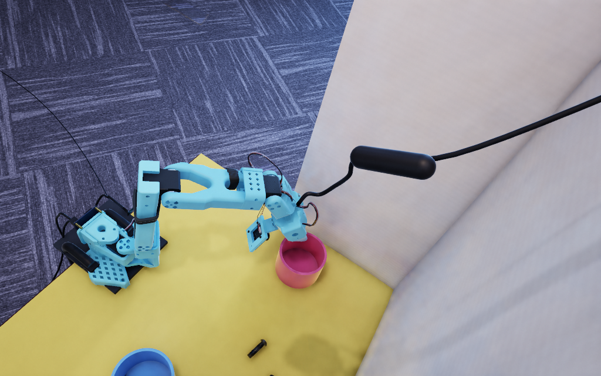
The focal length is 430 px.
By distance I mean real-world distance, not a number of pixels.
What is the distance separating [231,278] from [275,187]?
22.4 cm

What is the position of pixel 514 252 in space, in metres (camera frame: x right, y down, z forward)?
(0.161, 0.048, 0.322)

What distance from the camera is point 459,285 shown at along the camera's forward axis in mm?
407

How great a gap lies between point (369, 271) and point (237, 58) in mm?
1701

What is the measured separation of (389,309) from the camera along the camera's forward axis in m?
0.705

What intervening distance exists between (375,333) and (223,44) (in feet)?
6.233

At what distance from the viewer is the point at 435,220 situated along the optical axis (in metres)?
0.598

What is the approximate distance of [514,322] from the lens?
10.23 inches

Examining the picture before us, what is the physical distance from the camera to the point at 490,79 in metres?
0.428

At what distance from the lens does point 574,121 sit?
0.350 m

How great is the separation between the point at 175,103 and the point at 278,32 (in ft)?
2.606

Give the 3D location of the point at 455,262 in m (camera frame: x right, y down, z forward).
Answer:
(0.169, 0.082, 0.466)

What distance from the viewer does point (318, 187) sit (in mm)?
694

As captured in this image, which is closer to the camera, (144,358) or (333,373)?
(144,358)

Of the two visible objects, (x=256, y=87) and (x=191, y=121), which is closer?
(x=191, y=121)

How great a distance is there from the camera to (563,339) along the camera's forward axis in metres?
0.201

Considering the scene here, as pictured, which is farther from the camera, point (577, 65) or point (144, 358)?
point (144, 358)
